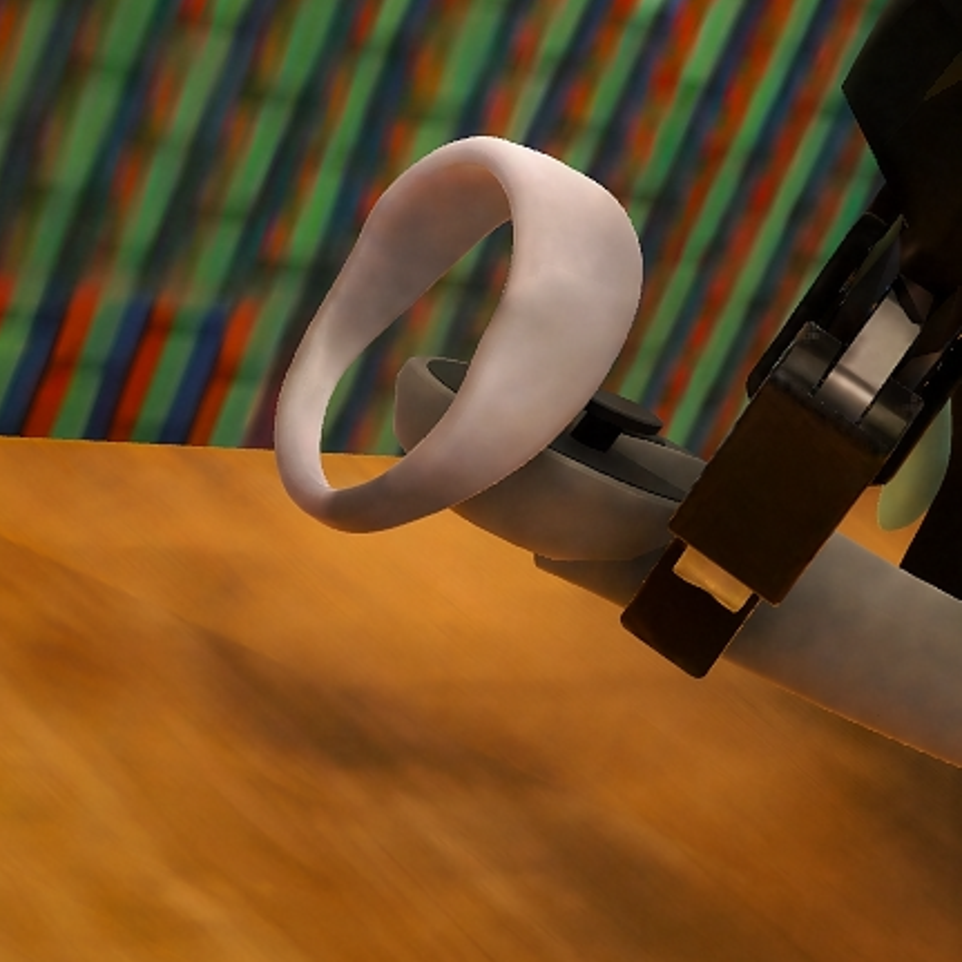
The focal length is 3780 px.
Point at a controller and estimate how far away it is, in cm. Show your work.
Location: (505, 456)
Endpoints: (328, 292), (702, 458)
Apparent span = √((702 − 328)² + (458 − 292)²) = 409 px
Physical span ≈ 8.9 cm
Depth = focal length × physical span ÷ apparent span = 3780 × 8.9 ÷ 409 = 82.3 cm
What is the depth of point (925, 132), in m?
0.702
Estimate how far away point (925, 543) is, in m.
0.964
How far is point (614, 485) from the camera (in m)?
0.782
